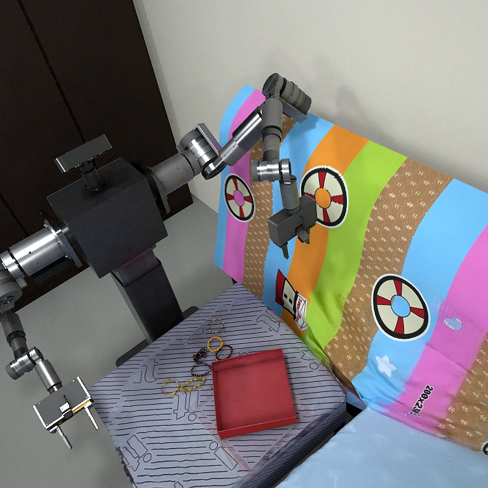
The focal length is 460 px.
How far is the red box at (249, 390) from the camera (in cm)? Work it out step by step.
True span: about 25.5 cm
Opposite edges: (242, 355), (258, 431)
Span in the image = sqrt((258 - 242)^2 + (431 - 355)^2) = 78 px
Distance = focal length * true span / span in the image = 460 * 25.5 / 78 = 150.4 cm
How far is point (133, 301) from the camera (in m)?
1.677
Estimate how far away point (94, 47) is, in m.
2.163
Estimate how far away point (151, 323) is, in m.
1.793
